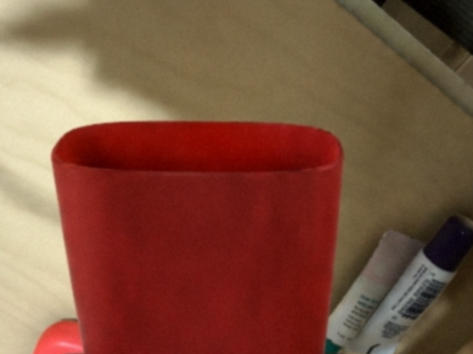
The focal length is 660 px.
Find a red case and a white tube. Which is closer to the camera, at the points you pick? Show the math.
Red case: at (237, 275), depth ~ 9.6 cm
White tube: at (390, 319), depth ~ 30.3 cm
Depths: 9.6 < 30.3
Answer: red case
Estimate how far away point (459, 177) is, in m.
0.285
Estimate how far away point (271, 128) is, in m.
0.104
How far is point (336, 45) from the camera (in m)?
0.257
